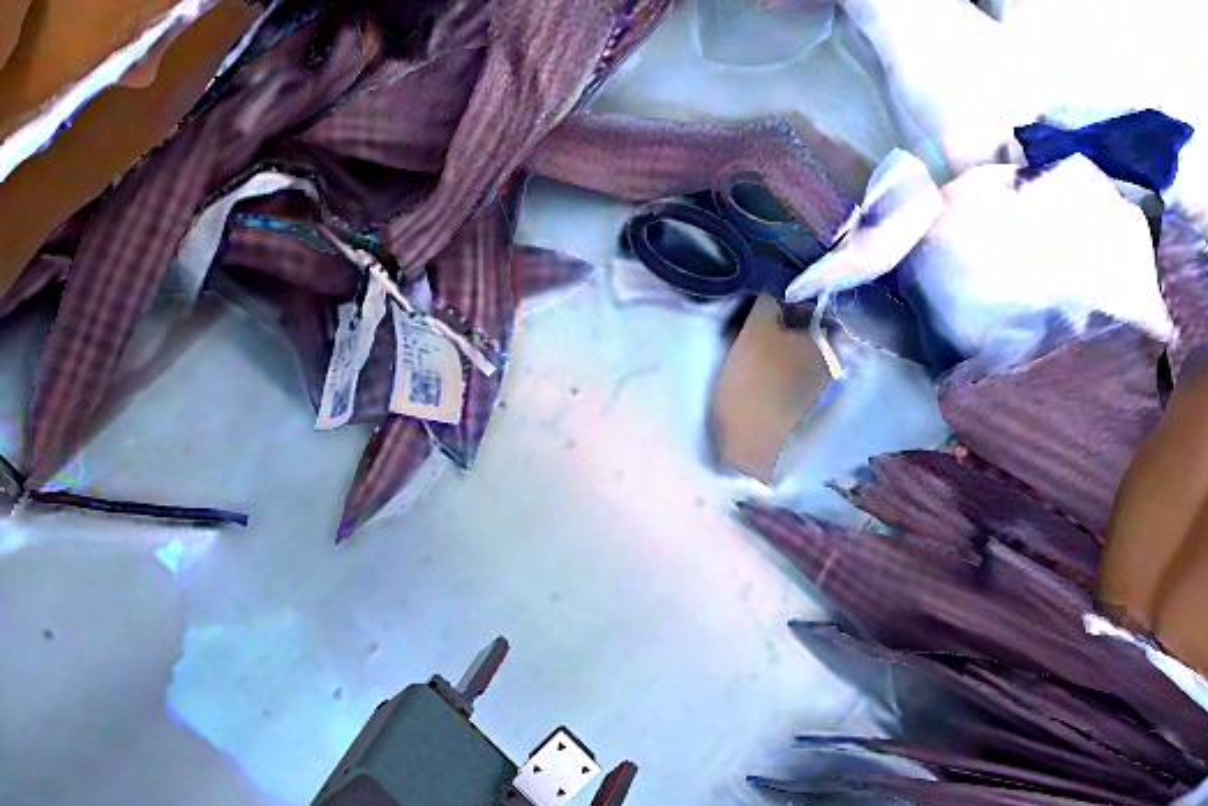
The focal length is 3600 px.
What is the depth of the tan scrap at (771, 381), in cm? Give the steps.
True size ≈ 8.5 cm
Endpoints: (727, 466), (799, 328)
Size in the image = √((799 − 727)² + (466 − 328)²) = 156 px
Distance = focal length × true size ÷ size in the image = 3600 × 8.5 ÷ 156 = 196.2 cm
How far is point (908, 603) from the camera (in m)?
1.883
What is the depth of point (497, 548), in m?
1.920
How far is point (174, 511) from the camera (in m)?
1.909
